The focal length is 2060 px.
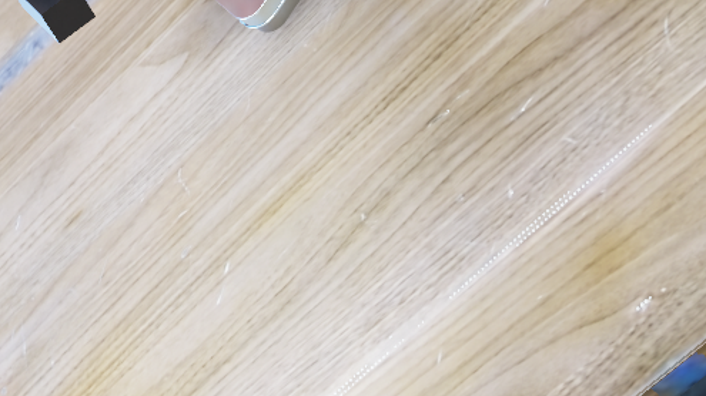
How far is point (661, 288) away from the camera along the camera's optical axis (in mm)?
945

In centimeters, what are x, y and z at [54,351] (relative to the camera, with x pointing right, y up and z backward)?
(-17.1, -8.8, -119.4)

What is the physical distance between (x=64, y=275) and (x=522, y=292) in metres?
0.329

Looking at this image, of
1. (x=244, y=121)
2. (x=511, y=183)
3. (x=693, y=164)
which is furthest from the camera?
(x=244, y=121)

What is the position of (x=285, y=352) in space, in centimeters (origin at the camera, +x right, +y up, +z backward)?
(-3.5, -8.1, -108.0)

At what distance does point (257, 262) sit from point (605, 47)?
0.760 feet

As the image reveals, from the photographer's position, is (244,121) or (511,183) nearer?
(511,183)

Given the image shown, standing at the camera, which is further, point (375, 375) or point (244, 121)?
point (244, 121)

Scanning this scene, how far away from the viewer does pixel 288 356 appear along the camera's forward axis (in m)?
1.078

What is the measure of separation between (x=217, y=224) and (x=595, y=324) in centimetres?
26.5

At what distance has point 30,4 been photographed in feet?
3.557

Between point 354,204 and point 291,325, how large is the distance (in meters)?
0.072

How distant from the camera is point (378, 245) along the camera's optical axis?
106.3 centimetres

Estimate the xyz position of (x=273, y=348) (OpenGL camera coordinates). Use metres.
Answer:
(-0.042, -0.079, -1.087)

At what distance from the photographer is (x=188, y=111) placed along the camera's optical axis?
1.187m

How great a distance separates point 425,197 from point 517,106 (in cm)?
6.7

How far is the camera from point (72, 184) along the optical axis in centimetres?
123.1

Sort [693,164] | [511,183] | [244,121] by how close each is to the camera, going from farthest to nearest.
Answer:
[244,121] > [511,183] > [693,164]

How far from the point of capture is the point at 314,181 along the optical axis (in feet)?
3.630

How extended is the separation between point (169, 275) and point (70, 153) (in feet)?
0.425

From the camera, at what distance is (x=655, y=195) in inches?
37.93

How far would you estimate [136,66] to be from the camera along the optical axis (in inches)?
48.36
